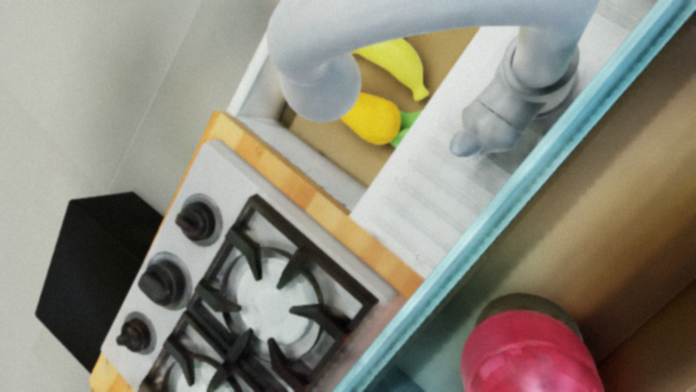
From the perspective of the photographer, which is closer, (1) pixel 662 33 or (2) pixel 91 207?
(1) pixel 662 33

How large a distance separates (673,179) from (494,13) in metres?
0.127

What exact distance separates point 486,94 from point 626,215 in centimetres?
9.7

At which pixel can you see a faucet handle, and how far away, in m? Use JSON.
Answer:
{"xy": [485, 134], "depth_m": 0.224}

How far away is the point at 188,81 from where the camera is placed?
3.561 ft

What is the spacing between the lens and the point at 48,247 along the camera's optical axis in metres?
1.416

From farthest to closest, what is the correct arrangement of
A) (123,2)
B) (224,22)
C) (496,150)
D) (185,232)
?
1. (123,2)
2. (224,22)
3. (185,232)
4. (496,150)

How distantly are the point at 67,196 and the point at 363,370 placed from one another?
4.971ft

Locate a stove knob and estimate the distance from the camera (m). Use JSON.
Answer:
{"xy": [133, 338], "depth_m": 0.404}

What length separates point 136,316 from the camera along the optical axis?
16.58 inches

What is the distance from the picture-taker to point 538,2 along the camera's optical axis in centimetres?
8.6

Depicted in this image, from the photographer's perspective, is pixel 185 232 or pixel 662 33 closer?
pixel 662 33

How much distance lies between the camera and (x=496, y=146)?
0.228m

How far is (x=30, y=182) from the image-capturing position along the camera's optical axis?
55.32 inches

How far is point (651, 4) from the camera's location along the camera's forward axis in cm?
23.7

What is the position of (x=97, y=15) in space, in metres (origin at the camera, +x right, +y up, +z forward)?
(-0.746, 0.535, 1.183)

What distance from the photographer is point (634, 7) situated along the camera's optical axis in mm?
240

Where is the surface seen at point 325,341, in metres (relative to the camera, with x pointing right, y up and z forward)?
(-0.019, -0.123, 0.337)

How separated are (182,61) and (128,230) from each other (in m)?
0.475
